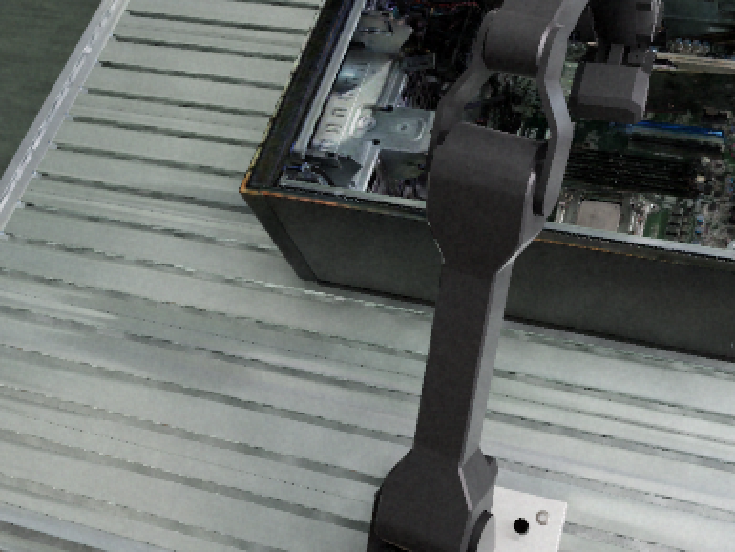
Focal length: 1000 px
Prompt: If I drew a straight line from the spot at 573,407 to the spot at 212,98, how long would it be in centimeters? Return JSON.
Response: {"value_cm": 55.2}

Prompt: If I drew a straight line from the spot at 304,463 to the spot at 657,505, how long would it be in centimeters? Return JSON.
Response: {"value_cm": 31.9}

Prompt: If I drew a straight line from the spot at 147,400 to the spot at 104,161, how long would it be in centimeters? Return JSON.
Response: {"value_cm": 30.3}

